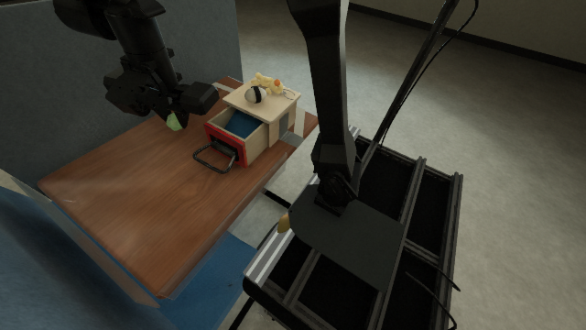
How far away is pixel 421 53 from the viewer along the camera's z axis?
415 mm

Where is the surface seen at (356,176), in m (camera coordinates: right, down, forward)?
(0.115, 0.021, 0.380)

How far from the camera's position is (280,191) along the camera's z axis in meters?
1.262

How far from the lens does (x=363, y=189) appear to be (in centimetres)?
54.0

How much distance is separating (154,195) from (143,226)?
0.070 metres

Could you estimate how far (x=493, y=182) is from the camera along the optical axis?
1.452 metres

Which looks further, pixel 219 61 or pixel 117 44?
pixel 219 61

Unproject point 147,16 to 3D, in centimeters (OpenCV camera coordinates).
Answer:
(-18.2, -18.6, 26.2)

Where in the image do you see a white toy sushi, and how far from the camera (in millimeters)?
(251,96), 494 millimeters

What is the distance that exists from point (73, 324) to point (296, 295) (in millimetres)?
300

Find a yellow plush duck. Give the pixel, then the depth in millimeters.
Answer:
[268,82], 554 millimeters

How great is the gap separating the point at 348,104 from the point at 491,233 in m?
1.337

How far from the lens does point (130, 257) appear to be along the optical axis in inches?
14.79

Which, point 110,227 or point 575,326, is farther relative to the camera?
point 575,326

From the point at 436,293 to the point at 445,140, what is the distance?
1693mm

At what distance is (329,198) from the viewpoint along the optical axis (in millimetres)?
411

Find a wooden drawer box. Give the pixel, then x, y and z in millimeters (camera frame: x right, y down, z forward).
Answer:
(268,110), at (-59, -133, 512)

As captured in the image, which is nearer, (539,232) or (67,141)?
(67,141)

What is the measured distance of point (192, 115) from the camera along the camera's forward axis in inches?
24.70

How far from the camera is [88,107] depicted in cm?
47.8
